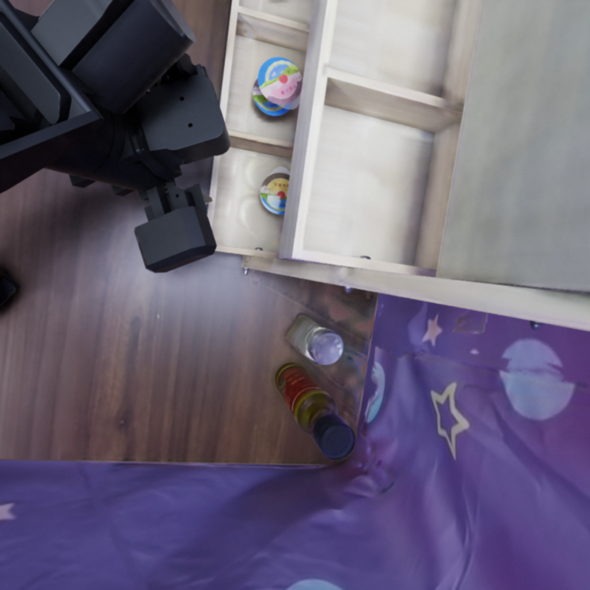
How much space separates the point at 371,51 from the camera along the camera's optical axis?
328 millimetres

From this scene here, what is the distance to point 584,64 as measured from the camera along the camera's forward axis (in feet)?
0.562

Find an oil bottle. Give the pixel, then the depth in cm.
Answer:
(295, 388), 44.6 cm

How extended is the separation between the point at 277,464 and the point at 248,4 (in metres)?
0.597

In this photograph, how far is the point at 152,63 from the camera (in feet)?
0.686

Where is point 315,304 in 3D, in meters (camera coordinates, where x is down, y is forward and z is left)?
(0.013, 0.536, -0.028)

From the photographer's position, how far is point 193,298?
1.629 ft

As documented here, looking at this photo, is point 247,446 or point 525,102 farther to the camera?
point 247,446

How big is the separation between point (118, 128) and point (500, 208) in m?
0.241

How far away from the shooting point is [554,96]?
0.606 ft

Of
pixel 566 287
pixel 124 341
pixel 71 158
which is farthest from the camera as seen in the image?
pixel 124 341

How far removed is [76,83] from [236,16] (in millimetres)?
311

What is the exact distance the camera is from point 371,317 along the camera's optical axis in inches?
21.93

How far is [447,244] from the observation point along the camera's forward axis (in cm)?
25.2

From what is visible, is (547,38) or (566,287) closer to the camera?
(566,287)

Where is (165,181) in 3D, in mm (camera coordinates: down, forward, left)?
(-95, 324, 108)

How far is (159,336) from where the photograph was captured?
1.613ft

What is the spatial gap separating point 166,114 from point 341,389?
0.416 m
